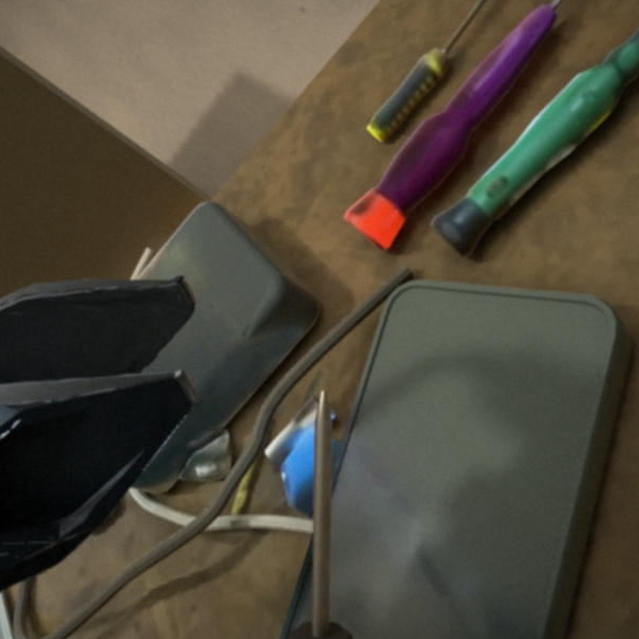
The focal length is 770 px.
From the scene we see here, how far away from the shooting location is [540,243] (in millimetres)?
252

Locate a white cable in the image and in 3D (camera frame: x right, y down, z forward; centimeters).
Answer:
(250, 523), at (-2.4, 7.1, 26.8)

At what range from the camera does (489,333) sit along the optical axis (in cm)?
23.4

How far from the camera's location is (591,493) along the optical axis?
0.206m

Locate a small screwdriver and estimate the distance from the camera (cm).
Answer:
(434, 64), 29.6 cm

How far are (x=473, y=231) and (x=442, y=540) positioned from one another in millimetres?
100

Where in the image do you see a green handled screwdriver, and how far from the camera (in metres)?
(458, 229), 0.253 metres

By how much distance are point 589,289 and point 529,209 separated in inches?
1.48

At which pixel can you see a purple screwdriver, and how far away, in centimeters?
[449, 140], 26.9 centimeters

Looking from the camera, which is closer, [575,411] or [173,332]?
[173,332]

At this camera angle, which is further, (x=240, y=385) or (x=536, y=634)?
(x=240, y=385)

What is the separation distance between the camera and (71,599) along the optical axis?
1.037 feet

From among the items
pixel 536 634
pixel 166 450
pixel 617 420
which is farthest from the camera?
pixel 166 450

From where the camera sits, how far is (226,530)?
28.3 centimetres

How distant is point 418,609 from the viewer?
0.706 ft

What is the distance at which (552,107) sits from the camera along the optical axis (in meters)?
0.248

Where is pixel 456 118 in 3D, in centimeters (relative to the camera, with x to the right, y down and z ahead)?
(4.9, -7.1, 27.2)

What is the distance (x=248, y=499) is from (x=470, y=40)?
19.7cm

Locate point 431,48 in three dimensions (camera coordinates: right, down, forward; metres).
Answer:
(0.046, -0.111, 0.314)

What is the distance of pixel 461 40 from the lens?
306 mm

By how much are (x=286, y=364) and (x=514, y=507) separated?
0.371 feet
